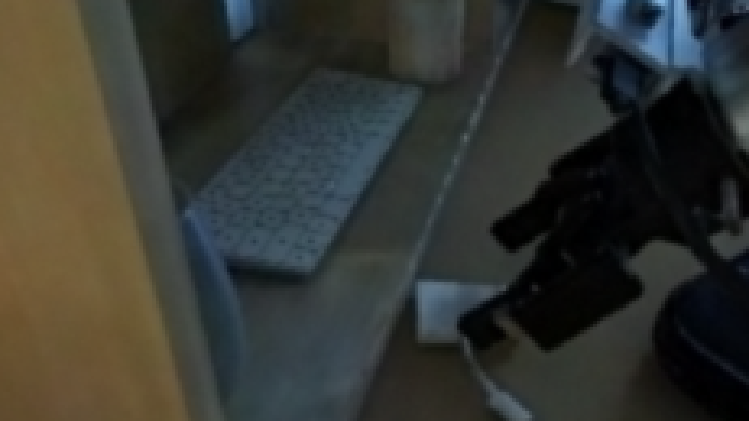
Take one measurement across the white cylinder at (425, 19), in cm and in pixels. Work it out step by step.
Real size ≈ 6.3 cm
Endpoints: (389, 19), (463, 19)
Size in the image = 463 − 389 = 74 px
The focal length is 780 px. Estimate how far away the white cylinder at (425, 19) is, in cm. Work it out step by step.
Depth = focal length × real size / size in the image = 780 × 6.3 / 74 = 66.4 cm
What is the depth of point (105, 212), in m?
0.184
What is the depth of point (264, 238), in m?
0.480
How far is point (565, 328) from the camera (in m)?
0.363
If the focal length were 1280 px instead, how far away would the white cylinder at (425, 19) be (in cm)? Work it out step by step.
Depth = focal length × real size / size in the image = 1280 × 6.3 / 74 = 109.0 cm
